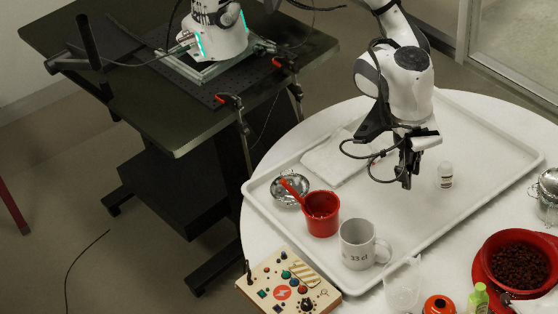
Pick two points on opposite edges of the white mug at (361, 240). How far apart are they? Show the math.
Actual span: about 11.9 cm
Edge pixels: (353, 217), (371, 266)
Span in the image = sqrt((371 - 353)^2 + (266 - 217)^2) = 52 px
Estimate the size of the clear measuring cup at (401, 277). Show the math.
Actual span: about 10.6 cm
Edge pixels: (400, 258), (405, 309)
Span in the image = sqrt((405 - 400)^2 + (309 - 258)^2) = 51 px
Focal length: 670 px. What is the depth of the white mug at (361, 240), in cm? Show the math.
Depth = focal length * actual span / span in the image = 670 * 11.9 / 52 = 153.3 cm
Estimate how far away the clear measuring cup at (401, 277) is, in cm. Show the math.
Depth = focal length * actual span / span in the image = 670 * 10.6 / 51 = 139.3 cm
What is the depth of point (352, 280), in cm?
148.2
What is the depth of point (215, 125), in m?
1.714
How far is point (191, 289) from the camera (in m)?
2.381
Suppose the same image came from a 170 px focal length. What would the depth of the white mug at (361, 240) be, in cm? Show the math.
Depth = focal length * actual span / span in the image = 170 * 11.9 / 52 = 38.9 cm
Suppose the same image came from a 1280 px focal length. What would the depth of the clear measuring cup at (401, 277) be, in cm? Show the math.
Depth = focal length * actual span / span in the image = 1280 * 10.6 / 51 = 266.0 cm
